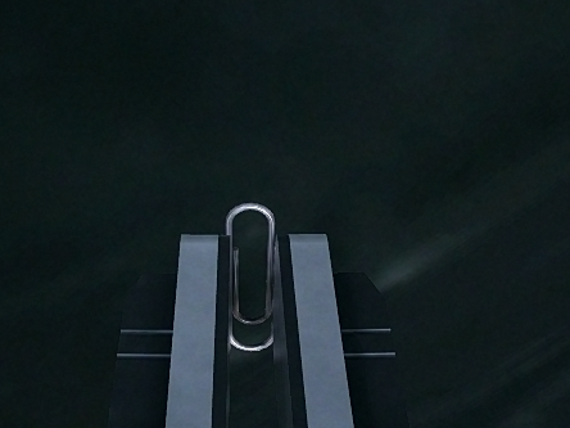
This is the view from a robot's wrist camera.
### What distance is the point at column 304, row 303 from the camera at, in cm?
12.6

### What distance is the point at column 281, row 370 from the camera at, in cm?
13.1

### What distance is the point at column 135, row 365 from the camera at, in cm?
12.3

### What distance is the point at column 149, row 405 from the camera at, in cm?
11.8

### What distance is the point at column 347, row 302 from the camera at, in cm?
13.3

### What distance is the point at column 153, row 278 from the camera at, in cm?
13.5

